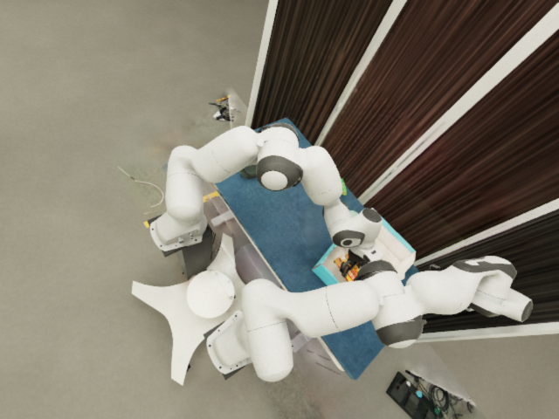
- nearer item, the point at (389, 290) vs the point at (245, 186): The point at (389, 290).
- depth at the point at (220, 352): 94.4 cm.
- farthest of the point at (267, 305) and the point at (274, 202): The point at (274, 202).
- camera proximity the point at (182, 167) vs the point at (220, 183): The point at (182, 167).
